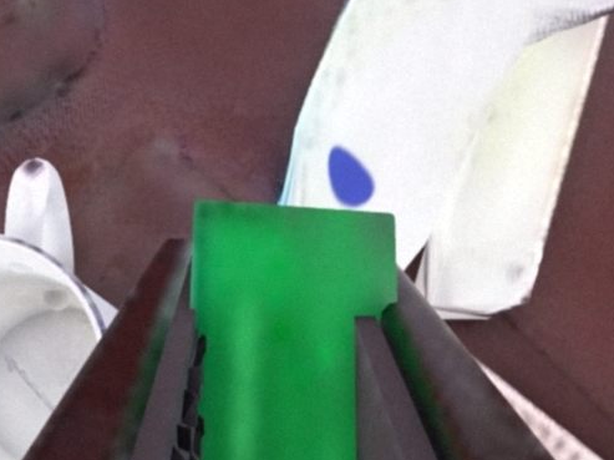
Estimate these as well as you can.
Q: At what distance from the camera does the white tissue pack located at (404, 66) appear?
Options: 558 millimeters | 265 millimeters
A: 265 millimeters
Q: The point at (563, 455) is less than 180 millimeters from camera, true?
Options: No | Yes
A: No
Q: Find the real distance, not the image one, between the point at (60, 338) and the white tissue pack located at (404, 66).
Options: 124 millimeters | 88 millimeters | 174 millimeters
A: 174 millimeters
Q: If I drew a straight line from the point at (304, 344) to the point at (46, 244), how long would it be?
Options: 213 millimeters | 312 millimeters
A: 213 millimeters
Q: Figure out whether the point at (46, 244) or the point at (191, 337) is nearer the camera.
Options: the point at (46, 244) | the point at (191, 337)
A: the point at (191, 337)
